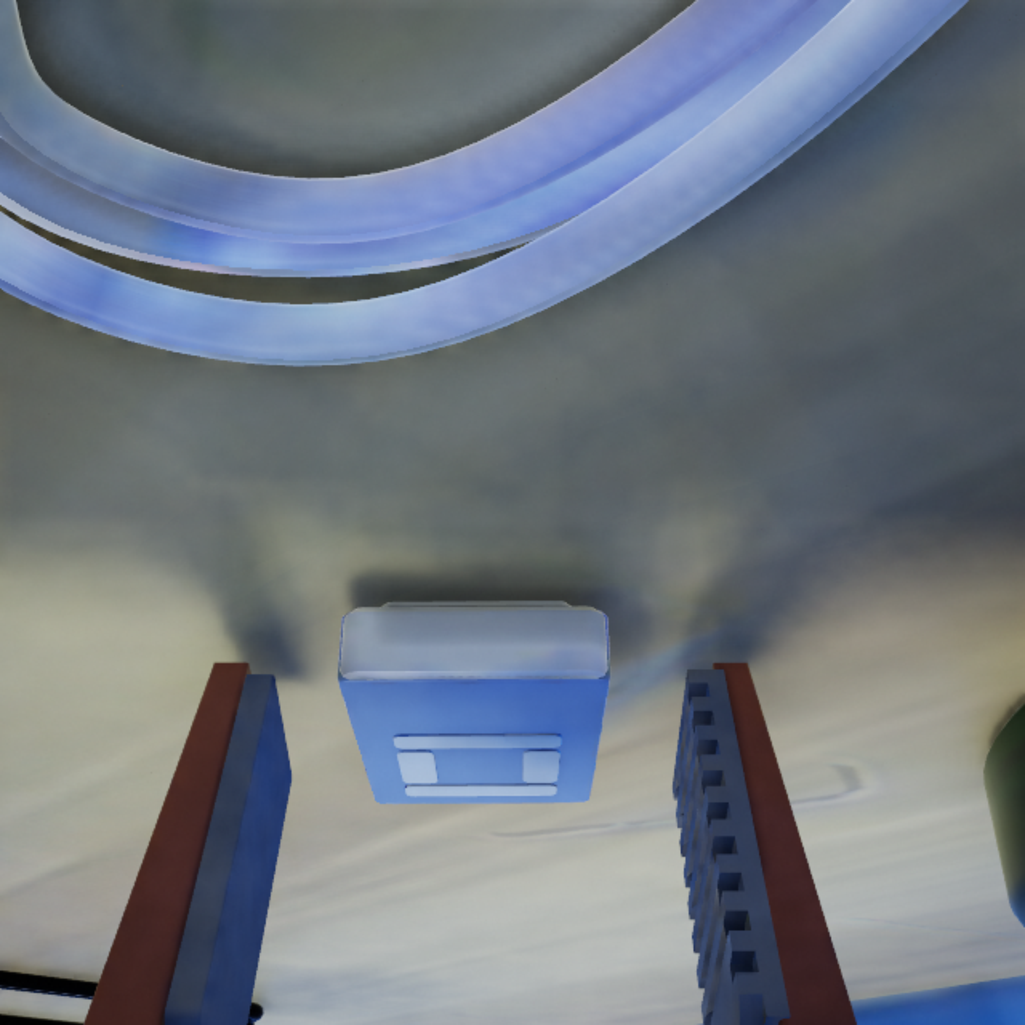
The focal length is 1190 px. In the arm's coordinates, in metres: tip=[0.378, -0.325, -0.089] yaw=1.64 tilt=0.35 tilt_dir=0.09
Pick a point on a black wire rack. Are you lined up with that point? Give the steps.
Black wire rack: at (26, 985)
Where the gripper would land: (482, 681)
Error right in the picture ≈ -0.118 m
Error up in the picture ≈ -0.188 m
Picture right, in the arm's axes = (cos(yaw), sin(yaw)) = (cos(1.64), sin(1.64)) = (-0.069, 0.998)
Picture up, in the arm's axes = (-sin(yaw), cos(yaw)) = (-0.998, -0.069)
Move = error right × picture right + error up × picture up = -0.118 × (-0.069, 0.998) + (-0.188) × (-0.998, -0.069) = (0.196, -0.105) m
Target = tip + move = (0.378, -0.325) + (0.196, -0.105) = (0.574, -0.430) m
Length of the move = √(0.196² + (-0.105)²) = 0.222 m
Lined up (within 0.02 m)? 0.222 ≥ 0.02, so no
